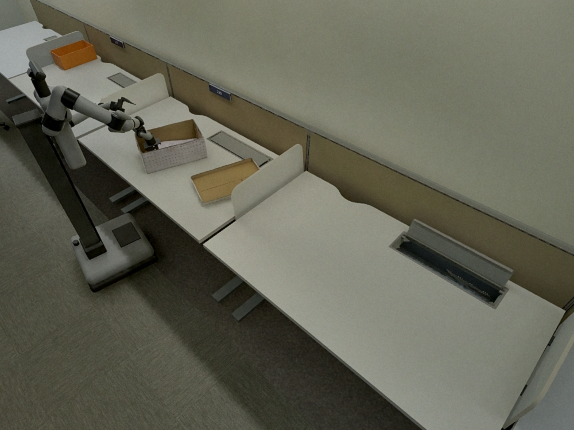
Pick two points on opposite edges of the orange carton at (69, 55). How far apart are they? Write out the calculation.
Real span ≈ 37.9 cm
Edges: (54, 61), (94, 48)
Span in pixels = √((94 - 54)² + (61 - 48)²) = 42 px
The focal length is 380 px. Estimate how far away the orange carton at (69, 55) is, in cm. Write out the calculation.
Depth = focal length × real span / span in pixels = 380 × 37.9 / 42 = 342.9 cm
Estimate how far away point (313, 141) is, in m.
2.149
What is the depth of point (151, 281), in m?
2.694
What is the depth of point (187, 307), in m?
2.534
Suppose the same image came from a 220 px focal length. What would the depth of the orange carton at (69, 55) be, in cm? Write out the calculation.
Depth = focal length × real span / span in pixels = 220 × 37.9 / 42 = 198.5 cm
